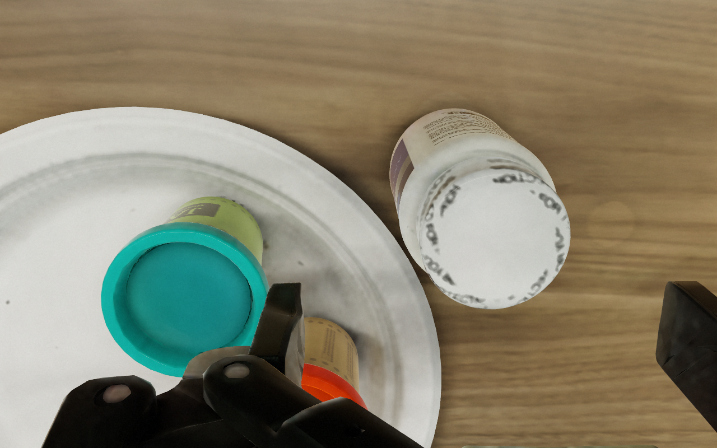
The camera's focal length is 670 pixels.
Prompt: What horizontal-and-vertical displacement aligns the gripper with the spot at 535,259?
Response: Right: 17 millimetres, then up: 7 millimetres

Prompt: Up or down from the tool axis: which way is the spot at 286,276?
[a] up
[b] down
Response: [b]

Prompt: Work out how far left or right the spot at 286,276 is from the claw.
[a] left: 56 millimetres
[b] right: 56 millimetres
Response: [a]

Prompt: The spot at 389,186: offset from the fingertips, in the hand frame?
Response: Left: 16 millimetres, then up: 3 millimetres, then forward: 89 millimetres

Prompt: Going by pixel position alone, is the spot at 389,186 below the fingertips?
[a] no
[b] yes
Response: [a]

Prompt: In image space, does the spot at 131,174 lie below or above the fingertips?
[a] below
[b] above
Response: [b]

